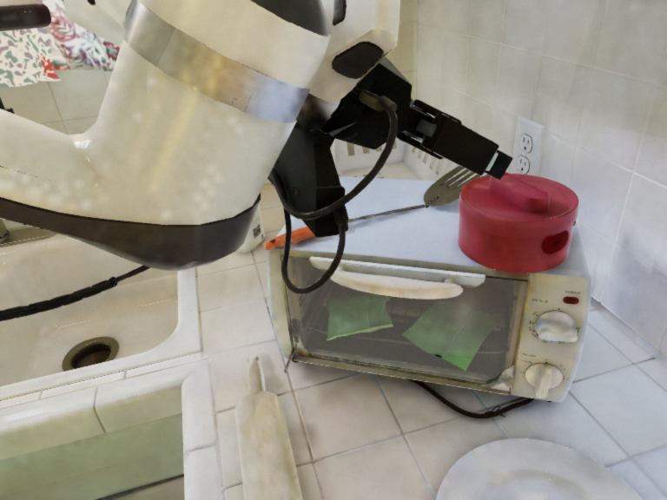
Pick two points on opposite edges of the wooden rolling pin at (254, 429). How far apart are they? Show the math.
Real size ≈ 5.6 cm
Endpoints: (237, 431), (286, 426)
Apparent size = √((286 - 237)² + (431 - 426)²) = 49 px
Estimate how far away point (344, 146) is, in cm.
121.2
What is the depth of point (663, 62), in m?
0.57
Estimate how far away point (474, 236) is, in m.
0.52
